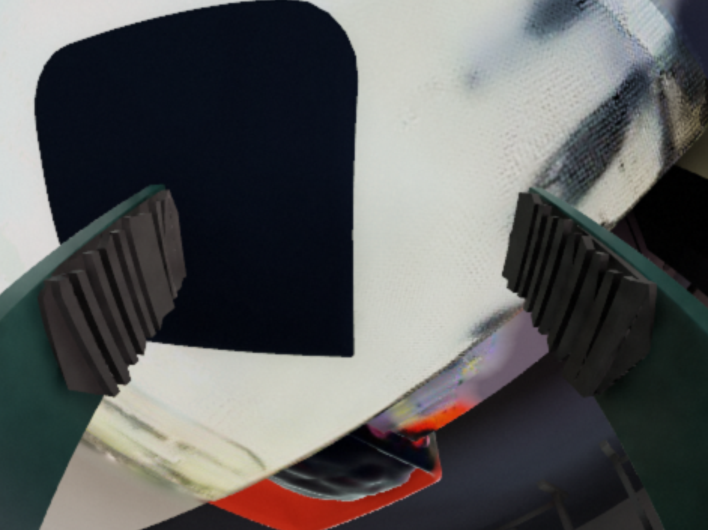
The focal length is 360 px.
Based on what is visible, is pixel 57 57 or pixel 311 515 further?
pixel 311 515

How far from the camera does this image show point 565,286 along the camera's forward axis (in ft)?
0.194

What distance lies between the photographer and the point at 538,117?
10.7cm

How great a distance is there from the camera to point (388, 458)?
66.3 centimetres

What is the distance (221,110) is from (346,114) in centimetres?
4.0

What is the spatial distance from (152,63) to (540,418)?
5.880 ft

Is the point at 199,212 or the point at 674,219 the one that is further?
the point at 674,219

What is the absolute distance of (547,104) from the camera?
10.4cm

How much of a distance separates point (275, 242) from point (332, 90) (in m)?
0.055

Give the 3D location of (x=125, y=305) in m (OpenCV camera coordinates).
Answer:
(-0.040, 0.007, 0.053)

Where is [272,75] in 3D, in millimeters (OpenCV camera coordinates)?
(-25, -58, 98)

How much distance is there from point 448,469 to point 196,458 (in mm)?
1740

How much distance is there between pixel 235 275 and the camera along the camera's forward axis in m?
0.130

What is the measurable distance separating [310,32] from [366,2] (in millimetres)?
20

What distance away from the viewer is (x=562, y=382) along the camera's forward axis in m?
1.295

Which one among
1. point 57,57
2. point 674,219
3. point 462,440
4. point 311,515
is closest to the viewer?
point 57,57

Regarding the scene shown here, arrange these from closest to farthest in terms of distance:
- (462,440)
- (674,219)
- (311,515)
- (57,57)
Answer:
(57,57), (674,219), (311,515), (462,440)

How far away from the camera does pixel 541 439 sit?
1.502m

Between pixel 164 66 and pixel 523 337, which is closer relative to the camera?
pixel 164 66

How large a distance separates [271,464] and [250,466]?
0.015 meters

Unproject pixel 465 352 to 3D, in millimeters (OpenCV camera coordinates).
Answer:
(51, 40, 155)

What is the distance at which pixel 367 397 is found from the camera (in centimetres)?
16.7

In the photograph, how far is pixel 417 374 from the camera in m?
0.160
